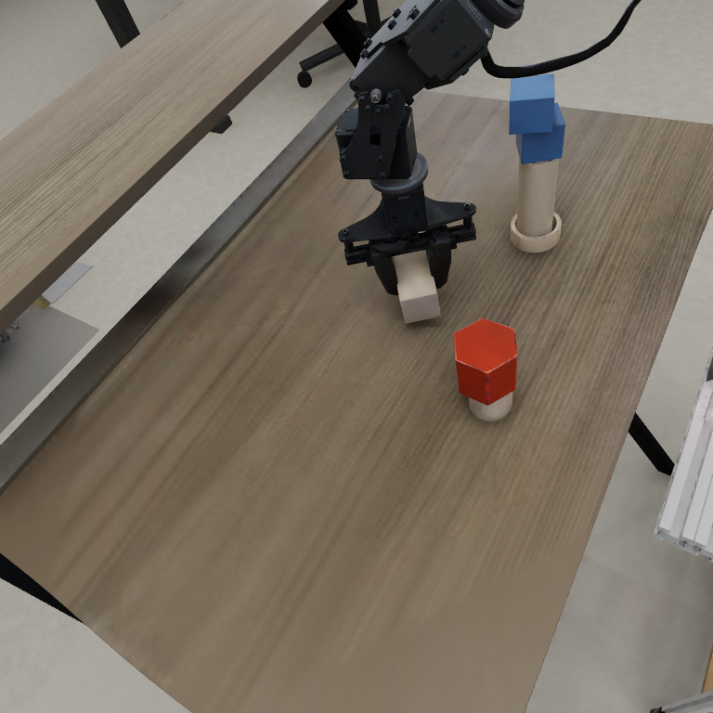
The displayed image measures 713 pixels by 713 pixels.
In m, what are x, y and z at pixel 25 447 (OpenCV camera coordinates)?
(-0.283, 0.077, 0.474)

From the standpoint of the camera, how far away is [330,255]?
543 millimetres

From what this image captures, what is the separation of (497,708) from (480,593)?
60mm

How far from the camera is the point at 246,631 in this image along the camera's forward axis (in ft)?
1.160

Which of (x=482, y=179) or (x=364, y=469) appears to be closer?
(x=364, y=469)

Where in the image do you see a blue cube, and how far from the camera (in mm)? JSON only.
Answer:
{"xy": [540, 97], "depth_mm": 379}

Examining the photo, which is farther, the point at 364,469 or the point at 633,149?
the point at 633,149

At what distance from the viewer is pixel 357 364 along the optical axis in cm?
45.9

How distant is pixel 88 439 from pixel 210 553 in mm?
164

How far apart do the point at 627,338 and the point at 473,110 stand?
1.155ft

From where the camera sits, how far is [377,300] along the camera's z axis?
49.6 cm

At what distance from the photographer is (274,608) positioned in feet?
1.176

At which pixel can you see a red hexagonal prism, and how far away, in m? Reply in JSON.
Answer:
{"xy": [498, 359], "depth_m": 0.348}

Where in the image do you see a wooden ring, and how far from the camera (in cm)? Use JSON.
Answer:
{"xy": [519, 240], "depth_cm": 48.8}

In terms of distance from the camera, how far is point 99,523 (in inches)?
16.59

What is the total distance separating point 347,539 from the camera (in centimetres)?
37.5

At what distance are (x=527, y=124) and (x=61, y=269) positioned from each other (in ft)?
1.161

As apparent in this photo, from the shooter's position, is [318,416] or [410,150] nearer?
[410,150]

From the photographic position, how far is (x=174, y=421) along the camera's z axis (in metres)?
0.463

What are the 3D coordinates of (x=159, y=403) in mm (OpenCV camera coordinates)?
(-170, 40, 478)

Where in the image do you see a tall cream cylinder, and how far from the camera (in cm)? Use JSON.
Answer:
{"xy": [533, 194], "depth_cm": 44.7}
